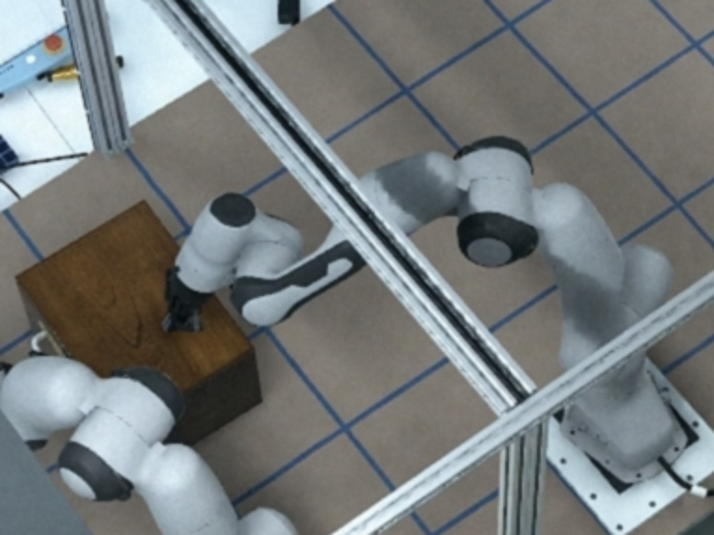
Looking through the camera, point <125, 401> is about 3.94 m away.
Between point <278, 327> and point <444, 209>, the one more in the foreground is point <444, 209>.
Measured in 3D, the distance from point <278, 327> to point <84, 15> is 0.65 m.
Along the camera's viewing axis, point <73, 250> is 4.58 m out.
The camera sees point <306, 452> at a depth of 4.63 m.
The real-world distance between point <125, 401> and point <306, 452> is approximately 0.74 m.
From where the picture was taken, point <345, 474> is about 4.61 m away.
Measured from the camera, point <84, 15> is 4.51 m away.
